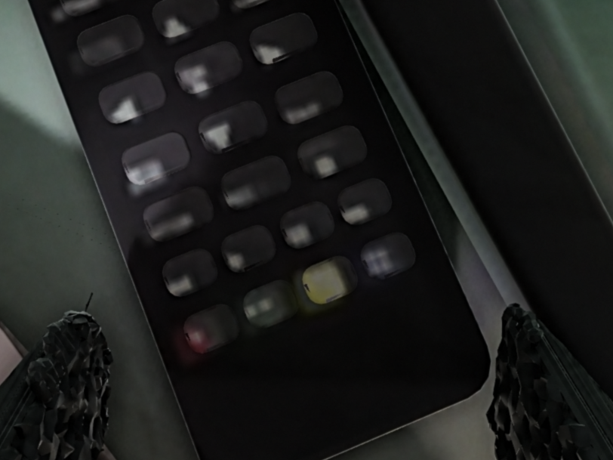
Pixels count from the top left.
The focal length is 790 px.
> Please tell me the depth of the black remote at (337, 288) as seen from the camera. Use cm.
Roughly 11.8cm.
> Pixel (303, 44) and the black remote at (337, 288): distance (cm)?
Roughly 3.9cm.
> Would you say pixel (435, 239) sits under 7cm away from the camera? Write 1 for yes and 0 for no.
0
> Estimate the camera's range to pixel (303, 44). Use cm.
Roughly 12.3cm.
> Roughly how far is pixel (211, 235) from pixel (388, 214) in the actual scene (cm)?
Roughly 2.7cm.
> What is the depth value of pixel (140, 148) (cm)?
Roughly 12.1cm.
